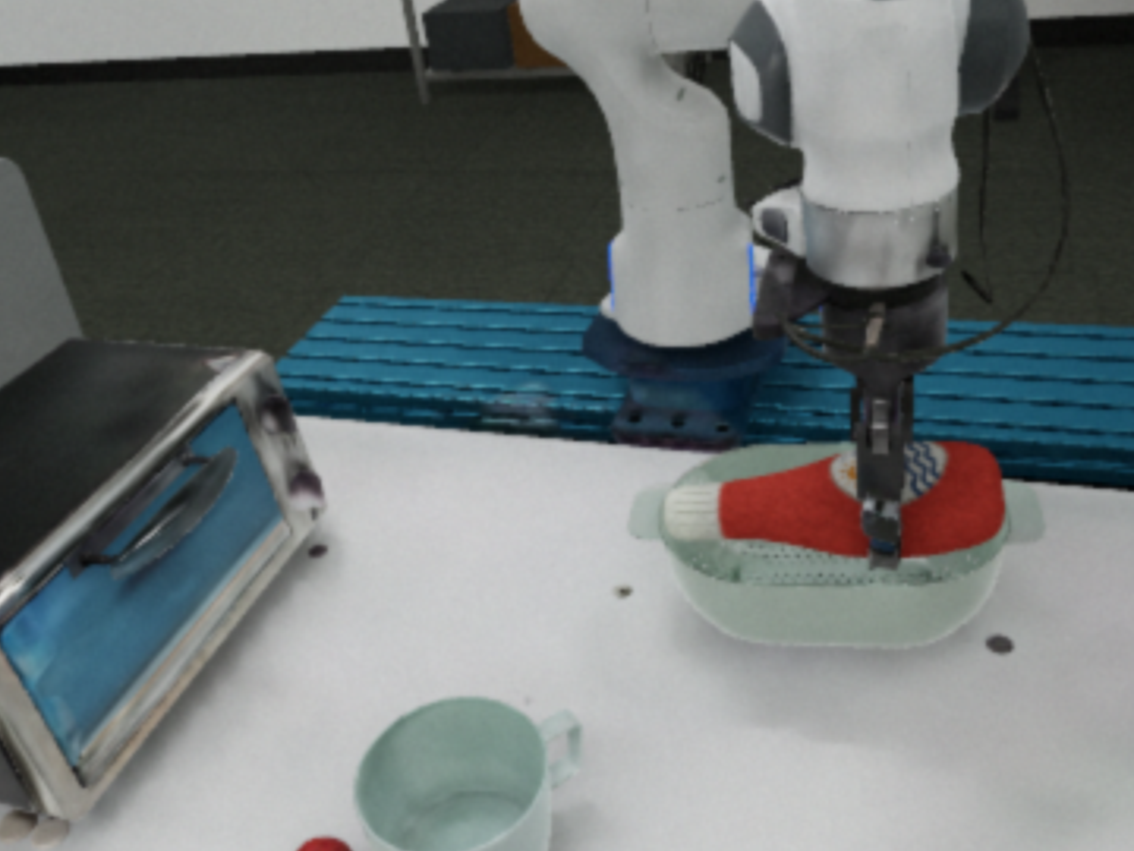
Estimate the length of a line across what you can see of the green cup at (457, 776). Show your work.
Physical size ≈ 14.4 cm
Endpoints: (355, 776), (569, 776)
Size in the image = 569 - 355 = 214 px
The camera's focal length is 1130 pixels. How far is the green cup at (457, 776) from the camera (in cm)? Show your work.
Depth = focal length · physical size / size in the image = 1130 · 14.4 / 214 = 76.0 cm
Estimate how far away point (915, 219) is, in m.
0.63
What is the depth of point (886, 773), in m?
0.78
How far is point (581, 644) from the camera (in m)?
0.92
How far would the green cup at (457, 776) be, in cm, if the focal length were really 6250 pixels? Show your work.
Depth = focal length · physical size / size in the image = 6250 · 14.4 / 214 = 420.6 cm
